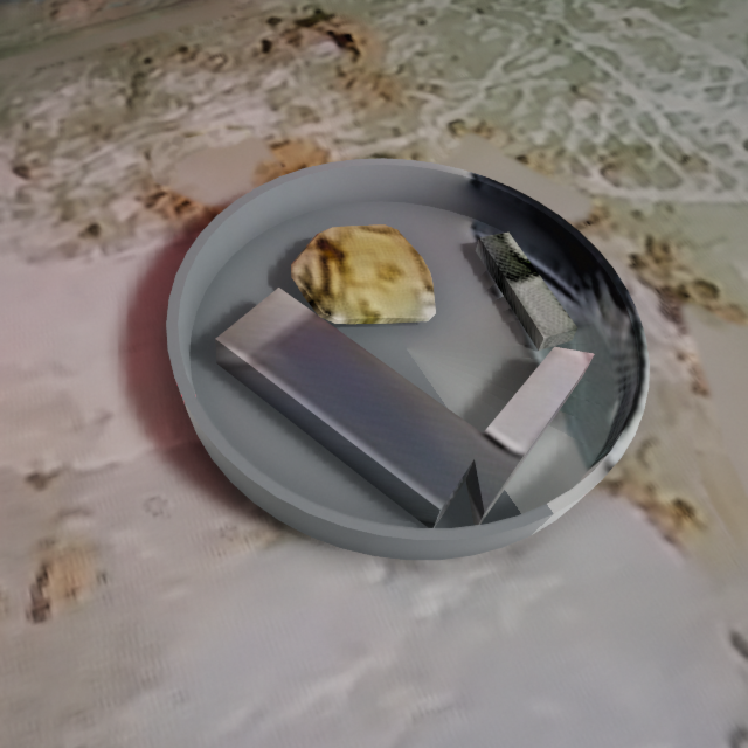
Prompt: Compared to 5 in, is the yellow scrap located at (x=341, y=293) wider?
Response: No.

Prompt: Work out how far the yellow scrap located at (x=341, y=293) is from the camera's viewpoint. (Unit: inches)
Response: 13.1 in.

